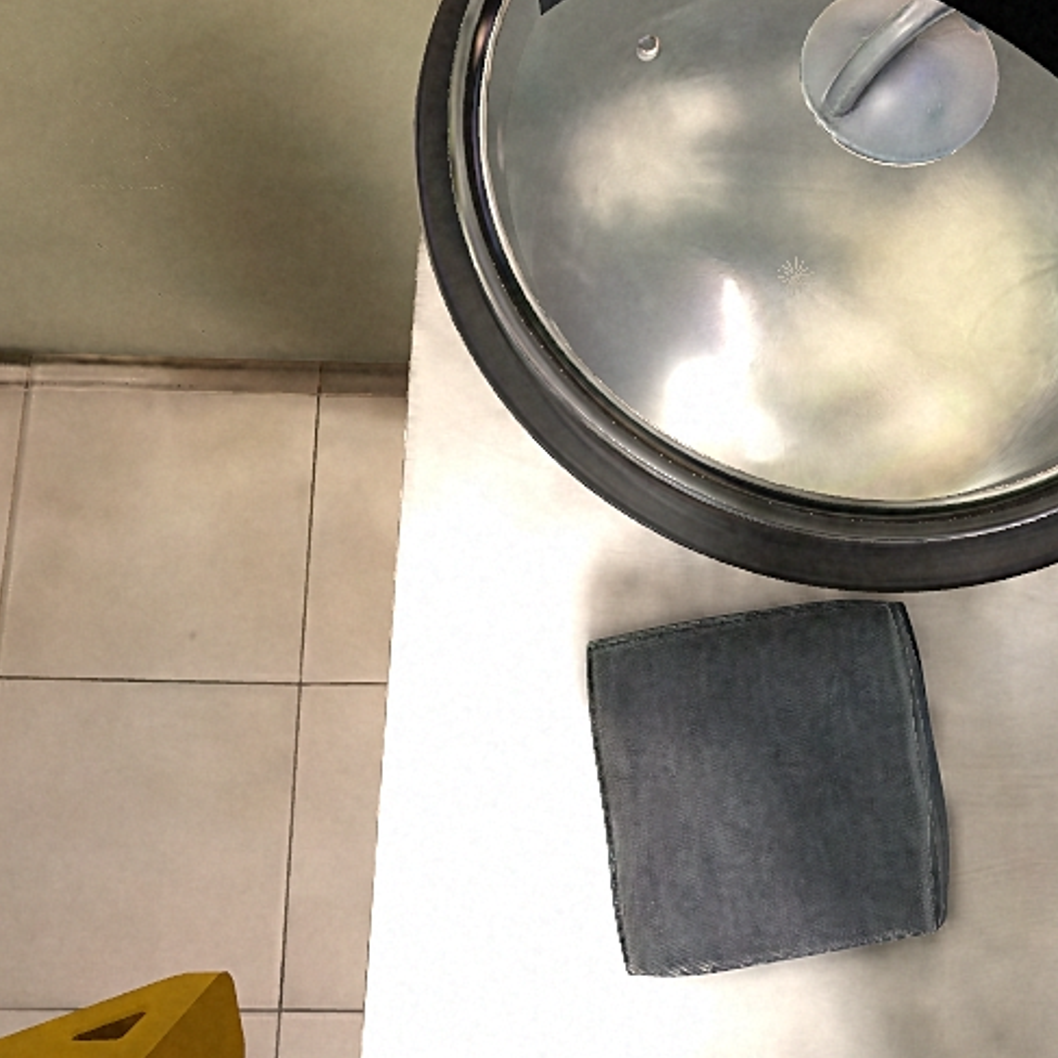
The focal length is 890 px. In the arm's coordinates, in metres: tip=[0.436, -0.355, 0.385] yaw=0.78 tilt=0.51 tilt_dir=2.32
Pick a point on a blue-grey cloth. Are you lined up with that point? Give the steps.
Blue-grey cloth: at (833, 781)
Going straight down, the gripper lands at: (620, 743)
Error right in the image ≈ 0.090 m
Error up in the image ≈ -0.016 m
Image right, in the arm's axes = (cos(yaw), sin(yaw)) = (cos(0.78), sin(0.78)) = (0.711, 0.703)
Image up, in the arm's axes = (-sin(yaw), cos(yaw)) = (-0.703, 0.711)
Move = error right × image right + error up × image up = 0.090 × (0.711, 0.703) + (-0.016) × (-0.703, 0.711) = (0.075, 0.052) m
Target = tip + move = (0.436, -0.355) + (0.075, 0.052) = (0.511, -0.303) m
Distance to move = √(0.075² + 0.052²) = 0.091 m
Lined up (within 0.02 m)? 0.091 ≥ 0.02, so no
